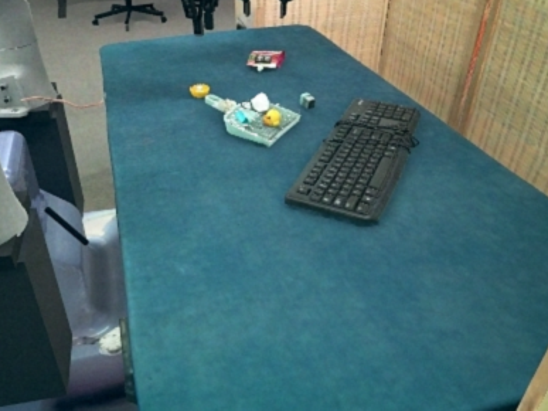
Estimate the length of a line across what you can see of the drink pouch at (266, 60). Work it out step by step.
Real span ≈ 10.3 cm
Edge pixels: (247, 60), (283, 60)
Apparent span = 283 − 247 = 36 px
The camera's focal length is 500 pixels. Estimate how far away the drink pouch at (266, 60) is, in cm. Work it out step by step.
Distance from the camera = focal length × real span ÷ apparent span = 500 × 10.3 ÷ 36 = 143.1 cm
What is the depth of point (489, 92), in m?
1.375
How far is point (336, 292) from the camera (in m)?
0.677
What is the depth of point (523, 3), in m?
1.216
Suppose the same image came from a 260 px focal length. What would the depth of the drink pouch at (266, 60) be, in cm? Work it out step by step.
Distance from the camera = focal length × real span ÷ apparent span = 260 × 10.3 ÷ 36 = 74.4 cm
